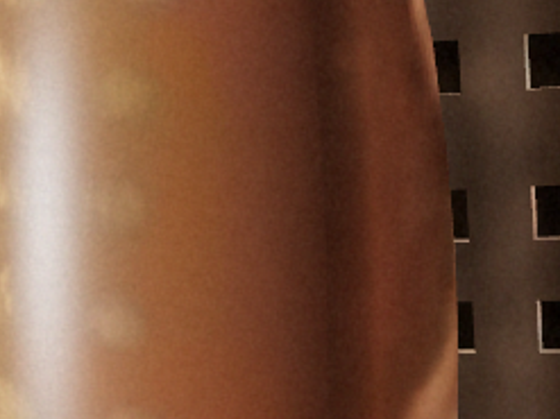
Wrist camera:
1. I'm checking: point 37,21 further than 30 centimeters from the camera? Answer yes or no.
No
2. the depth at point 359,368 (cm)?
Approx. 21.6 centimeters
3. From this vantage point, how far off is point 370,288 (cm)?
Approx. 21.8 centimeters
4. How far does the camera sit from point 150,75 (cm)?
Approx. 20.5 centimeters
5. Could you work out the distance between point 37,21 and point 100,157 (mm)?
Approx. 20 millimeters
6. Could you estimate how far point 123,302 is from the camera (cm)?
Approx. 20.6 centimeters
